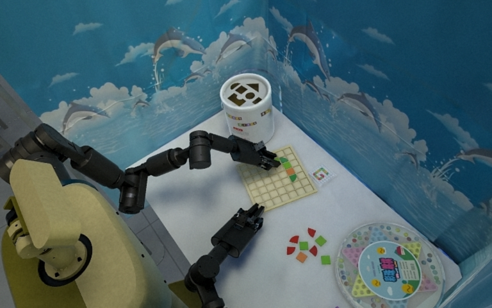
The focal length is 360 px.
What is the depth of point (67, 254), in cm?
56.8
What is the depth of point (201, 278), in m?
0.857
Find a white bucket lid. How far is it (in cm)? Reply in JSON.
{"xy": [266, 90], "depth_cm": 124.3}
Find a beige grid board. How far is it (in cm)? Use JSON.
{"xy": [268, 188], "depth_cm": 124.9}
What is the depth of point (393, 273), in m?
1.005
